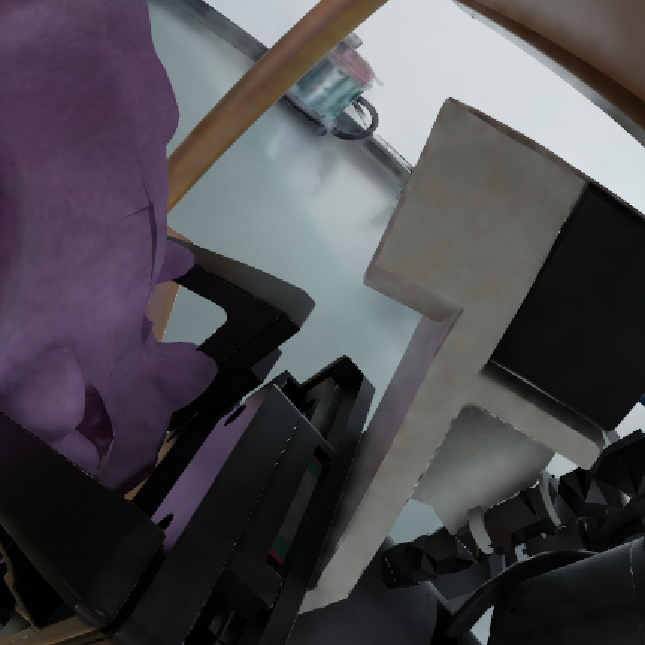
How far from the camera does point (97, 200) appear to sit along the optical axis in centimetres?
8.5

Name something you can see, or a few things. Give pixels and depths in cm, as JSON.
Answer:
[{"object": "purple folded cloth", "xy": [12, 202], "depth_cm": 7.0}]

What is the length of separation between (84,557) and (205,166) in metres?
0.26

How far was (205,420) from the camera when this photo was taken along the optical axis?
0.16 metres

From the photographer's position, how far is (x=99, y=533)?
68 mm

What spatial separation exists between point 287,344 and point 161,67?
1.17m

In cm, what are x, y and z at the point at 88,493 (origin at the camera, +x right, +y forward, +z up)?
(-3.4, 7.2, -2.4)

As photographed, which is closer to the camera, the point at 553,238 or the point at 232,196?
the point at 553,238

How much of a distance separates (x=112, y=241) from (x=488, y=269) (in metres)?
0.06

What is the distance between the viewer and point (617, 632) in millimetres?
94

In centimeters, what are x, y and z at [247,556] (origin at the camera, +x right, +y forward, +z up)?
(-1.2, 8.3, -3.8)

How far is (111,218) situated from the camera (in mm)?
87

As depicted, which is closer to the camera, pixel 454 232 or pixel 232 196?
pixel 454 232

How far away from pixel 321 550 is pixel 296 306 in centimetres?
6.7

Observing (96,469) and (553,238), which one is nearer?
(553,238)

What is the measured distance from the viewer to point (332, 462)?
4.65 inches

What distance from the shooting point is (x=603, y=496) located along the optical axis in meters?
0.08

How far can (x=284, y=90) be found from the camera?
0.868 ft
